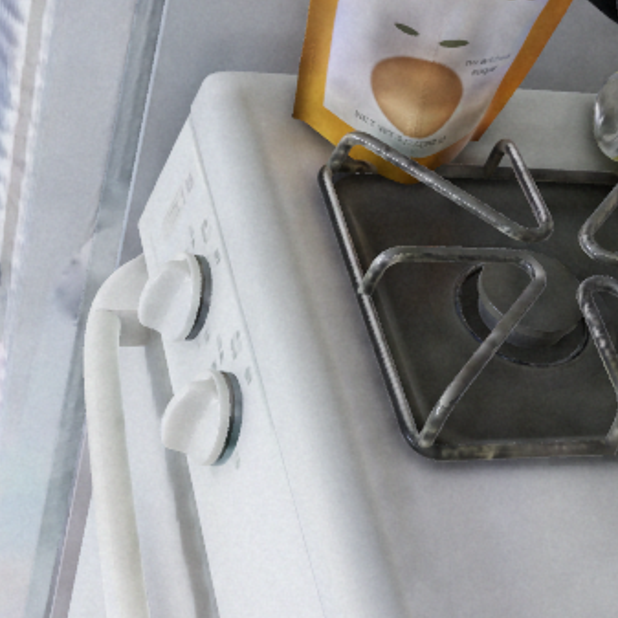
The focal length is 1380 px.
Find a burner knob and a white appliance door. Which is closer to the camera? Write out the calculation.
Burner knob: pixel (208, 435), depth ≈ 72.5 cm
White appliance door: pixel (39, 184), depth ≈ 90.7 cm
Comparison: 72.5 < 90.7
Closer: burner knob
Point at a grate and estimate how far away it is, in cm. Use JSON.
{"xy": [387, 369], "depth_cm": 69.8}
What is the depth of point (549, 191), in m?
0.849
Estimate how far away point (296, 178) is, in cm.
79.0
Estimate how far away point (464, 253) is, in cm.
72.5
